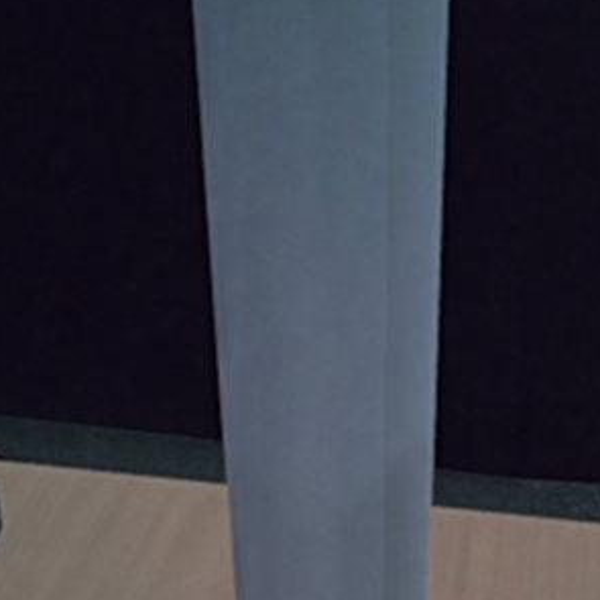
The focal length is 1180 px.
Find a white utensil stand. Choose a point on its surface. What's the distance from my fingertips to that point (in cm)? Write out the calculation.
Where the fingertips would meet: at (330, 381), depth ≈ 10.1 cm
White utensil stand: at (338, 297), depth ≈ 8.9 cm
Forward = object depth − fingertip depth = 8.9 − 10.1 = -1.2 cm
Right of the fingertips ≈ 0.1 cm
Down from the fingertips ≈ -0.6 cm
Total distance = √(forward² + right² + down²) = √((-1.2)² + 0.1² + (-0.6)²) = 1.3 cm
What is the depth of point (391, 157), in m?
0.085
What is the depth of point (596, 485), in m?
1.678
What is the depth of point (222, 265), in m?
0.092
